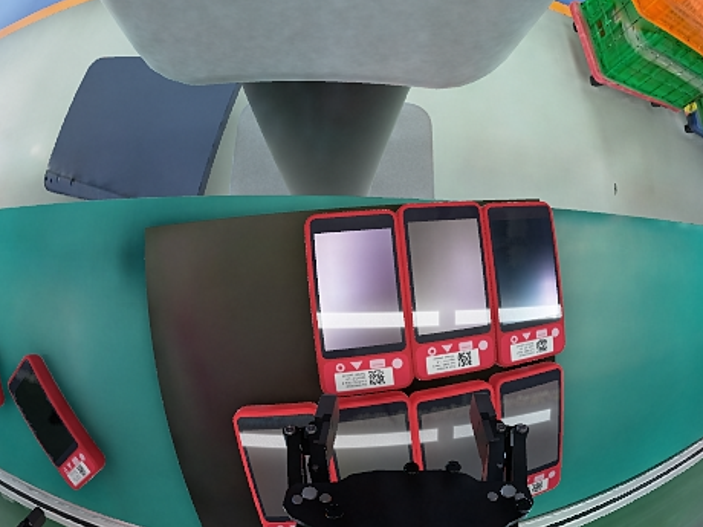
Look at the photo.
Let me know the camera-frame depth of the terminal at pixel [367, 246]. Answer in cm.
22.4 centimetres
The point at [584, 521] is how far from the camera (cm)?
23.6 centimetres
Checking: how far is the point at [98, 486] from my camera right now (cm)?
22.7 centimetres
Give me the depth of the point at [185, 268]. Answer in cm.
23.8 centimetres
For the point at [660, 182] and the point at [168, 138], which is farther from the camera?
the point at [660, 182]
